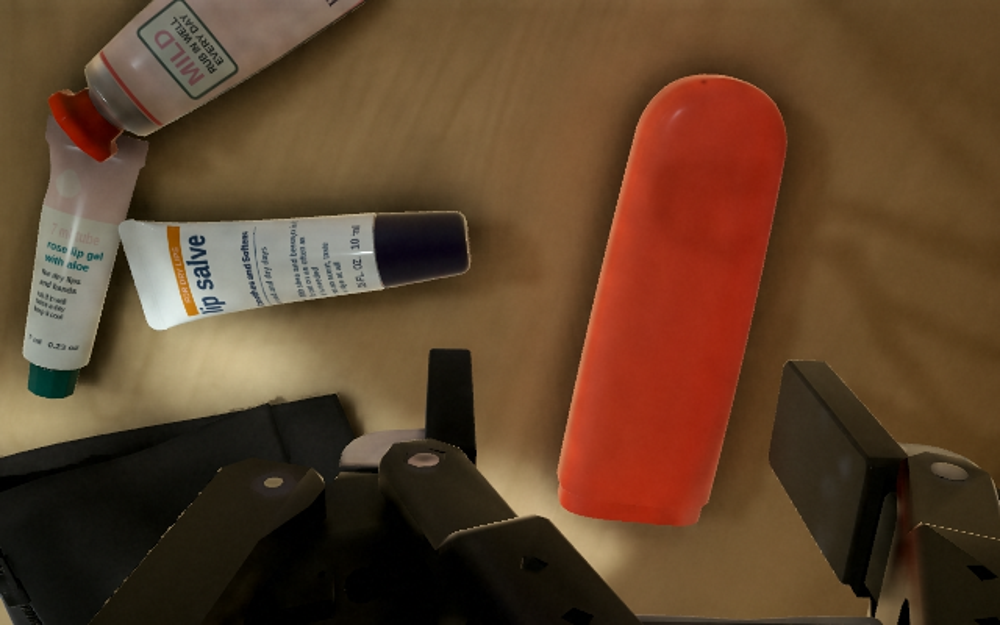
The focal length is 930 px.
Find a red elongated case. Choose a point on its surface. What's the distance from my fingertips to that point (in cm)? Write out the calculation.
Where the fingertips would meet: pixel (620, 395), depth ~ 17.1 cm
Red elongated case: pixel (655, 438), depth ~ 24.2 cm
Forward = object depth - fingertip depth = 24.2 - 17.1 = 7.1 cm
Right of the fingertips ~ 1.8 cm
Down from the fingertips ~ 1.7 cm
Distance = sqrt(forward**2 + right**2 + down**2) = sqrt(7.1**2 + 1.8**2 + 1.7**2) = 7.5 cm
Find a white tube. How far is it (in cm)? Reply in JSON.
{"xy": [241, 277], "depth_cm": 22.3}
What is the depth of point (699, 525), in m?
0.277
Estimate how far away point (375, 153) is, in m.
0.229
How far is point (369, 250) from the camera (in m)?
0.219
